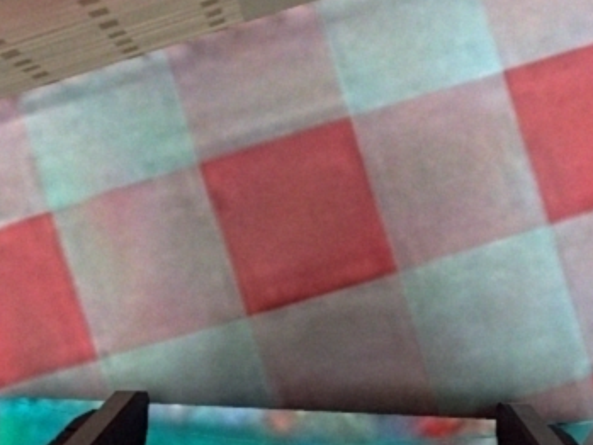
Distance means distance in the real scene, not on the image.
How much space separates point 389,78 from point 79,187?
0.08 m

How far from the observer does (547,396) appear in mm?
143

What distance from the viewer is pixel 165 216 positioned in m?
0.15

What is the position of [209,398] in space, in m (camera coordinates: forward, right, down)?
(0.148, -0.022, 0.046)

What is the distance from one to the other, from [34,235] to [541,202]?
130 mm

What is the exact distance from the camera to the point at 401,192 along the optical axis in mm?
148

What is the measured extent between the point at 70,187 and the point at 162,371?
0.05 m

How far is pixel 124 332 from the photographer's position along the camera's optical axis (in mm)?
150

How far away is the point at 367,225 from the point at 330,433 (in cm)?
5.3

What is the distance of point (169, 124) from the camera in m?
0.15

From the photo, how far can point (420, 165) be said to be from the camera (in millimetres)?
149

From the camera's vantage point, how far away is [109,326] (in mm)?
150

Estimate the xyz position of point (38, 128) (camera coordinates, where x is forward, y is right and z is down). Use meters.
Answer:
(0.154, -0.066, -0.024)

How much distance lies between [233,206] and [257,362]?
41mm

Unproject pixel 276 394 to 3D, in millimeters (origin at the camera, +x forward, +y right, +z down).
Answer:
(147, -5, 45)

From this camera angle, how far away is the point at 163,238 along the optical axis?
0.495ft

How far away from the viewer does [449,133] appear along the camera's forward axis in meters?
0.15
